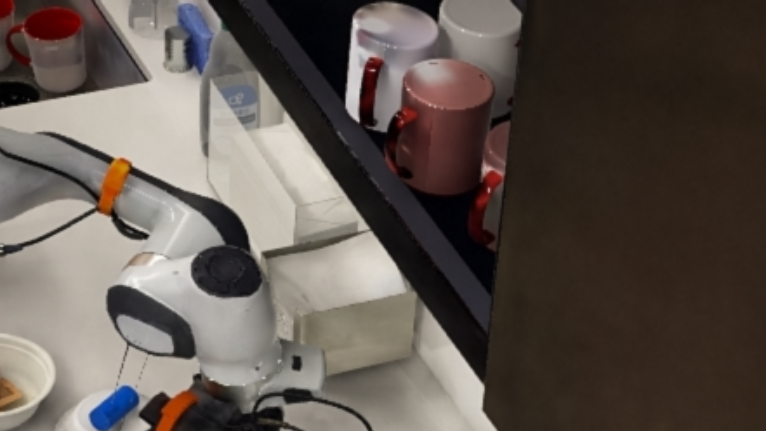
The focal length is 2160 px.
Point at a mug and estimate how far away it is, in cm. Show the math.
Pixel: (426, 160)
Endpoints: (426, 192), (450, 59)
Size in the image = √((450 - 426)² + (192 - 59)²) = 135 px
Real size ≈ 12.1 cm
Depth = focal length · real size / size in the image = 2160 · 12.1 / 135 = 193.6 cm
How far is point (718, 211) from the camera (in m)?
1.400
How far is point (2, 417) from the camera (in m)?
2.551
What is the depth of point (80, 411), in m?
2.577
